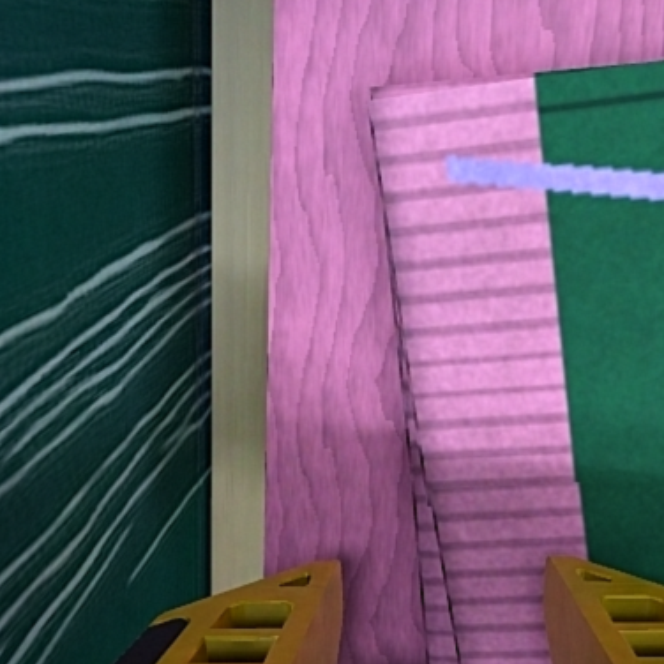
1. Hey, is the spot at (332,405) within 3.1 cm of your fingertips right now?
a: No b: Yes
a
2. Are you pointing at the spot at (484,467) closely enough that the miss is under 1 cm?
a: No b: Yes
a
